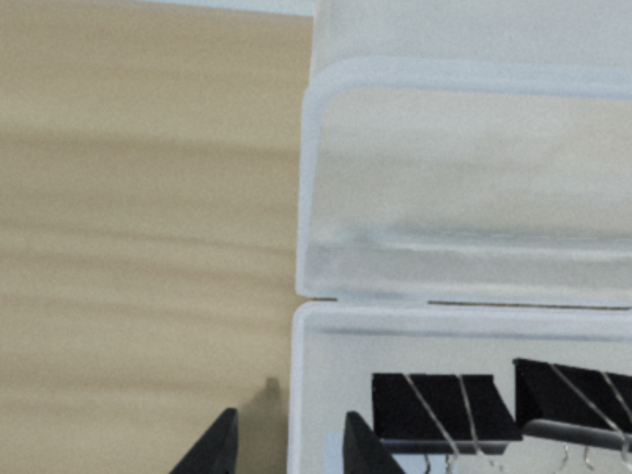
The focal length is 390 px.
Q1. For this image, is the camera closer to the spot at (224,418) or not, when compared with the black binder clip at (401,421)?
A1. Yes.

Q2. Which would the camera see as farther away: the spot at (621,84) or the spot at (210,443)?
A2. The spot at (210,443).

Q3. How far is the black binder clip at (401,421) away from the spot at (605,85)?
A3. 12.6 cm.

